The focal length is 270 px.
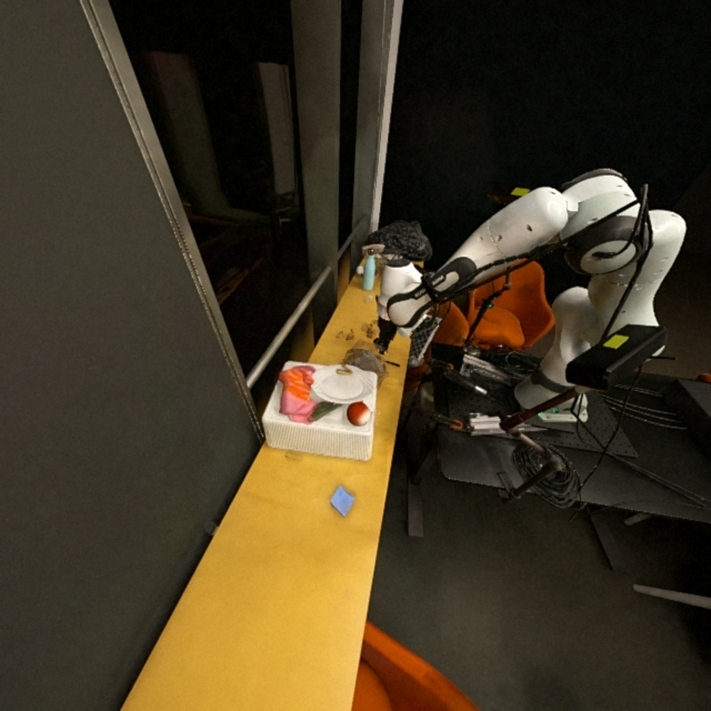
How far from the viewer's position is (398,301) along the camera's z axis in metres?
0.690

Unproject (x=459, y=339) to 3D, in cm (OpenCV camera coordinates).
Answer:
(55.3, -8.6, 142.2)

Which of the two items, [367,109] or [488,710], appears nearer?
[488,710]

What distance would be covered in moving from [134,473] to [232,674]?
50.5cm

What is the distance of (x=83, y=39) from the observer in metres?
0.306

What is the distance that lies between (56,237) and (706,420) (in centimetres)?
167.8

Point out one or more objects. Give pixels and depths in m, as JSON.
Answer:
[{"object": "white paper plate", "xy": [352, 389], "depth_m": 0.925}]

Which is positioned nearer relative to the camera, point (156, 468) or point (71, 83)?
point (71, 83)

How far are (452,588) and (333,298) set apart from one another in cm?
165.0

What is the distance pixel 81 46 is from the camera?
0.306 m

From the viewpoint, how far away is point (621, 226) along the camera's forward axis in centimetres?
42.0

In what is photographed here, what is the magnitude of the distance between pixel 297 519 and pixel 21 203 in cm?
85.0

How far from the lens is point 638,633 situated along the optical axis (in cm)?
119.8

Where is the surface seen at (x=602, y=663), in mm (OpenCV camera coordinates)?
(1042, 1300, 1126)

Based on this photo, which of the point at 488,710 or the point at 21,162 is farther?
the point at 488,710

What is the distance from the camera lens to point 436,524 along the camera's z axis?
145.3cm

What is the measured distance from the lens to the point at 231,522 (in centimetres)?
78.4

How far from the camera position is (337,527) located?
0.791 meters
